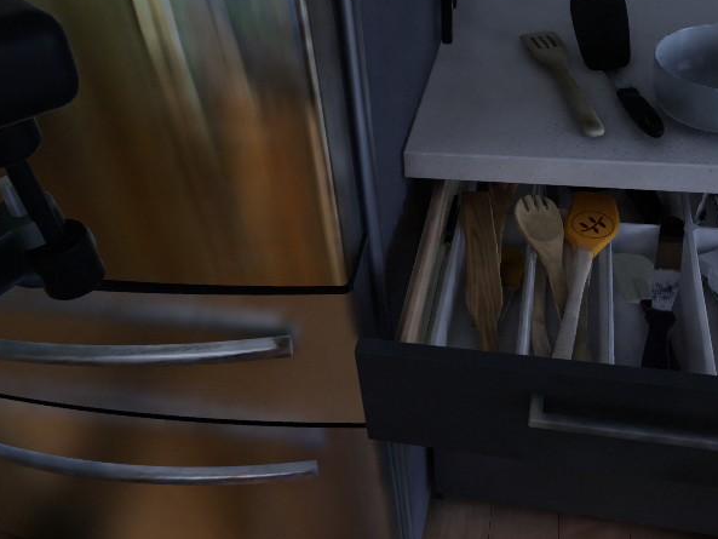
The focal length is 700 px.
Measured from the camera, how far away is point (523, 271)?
896 mm

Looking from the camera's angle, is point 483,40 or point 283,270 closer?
point 283,270

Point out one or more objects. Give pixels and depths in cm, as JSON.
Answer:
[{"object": "yellow-headed utensil", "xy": [592, 212], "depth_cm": 88.3}, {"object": "open drawer", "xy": [469, 402], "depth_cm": 69.9}, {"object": "wooden utensil", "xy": [486, 303], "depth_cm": 82.3}, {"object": "black spatula", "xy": [609, 28], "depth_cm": 96.5}]

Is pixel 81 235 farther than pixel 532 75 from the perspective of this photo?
No

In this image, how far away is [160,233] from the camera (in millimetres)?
718

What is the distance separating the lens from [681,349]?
30.80 inches

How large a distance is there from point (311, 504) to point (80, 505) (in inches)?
17.66

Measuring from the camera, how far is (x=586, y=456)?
0.715 m

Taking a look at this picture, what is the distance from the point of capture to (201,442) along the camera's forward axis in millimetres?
981

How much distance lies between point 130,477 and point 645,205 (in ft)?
2.617

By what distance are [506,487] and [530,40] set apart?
2.712 ft

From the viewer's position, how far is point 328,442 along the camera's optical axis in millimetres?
942

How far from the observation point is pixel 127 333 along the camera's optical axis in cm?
83.6

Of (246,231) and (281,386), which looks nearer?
(246,231)

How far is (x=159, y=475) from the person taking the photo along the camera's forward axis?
95.1 cm

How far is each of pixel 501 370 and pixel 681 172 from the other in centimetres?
33.6

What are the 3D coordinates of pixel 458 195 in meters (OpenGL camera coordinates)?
(0.143, 0.106, -1.002)

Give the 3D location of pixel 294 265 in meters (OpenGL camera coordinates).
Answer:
(-0.067, 0.004, -0.725)
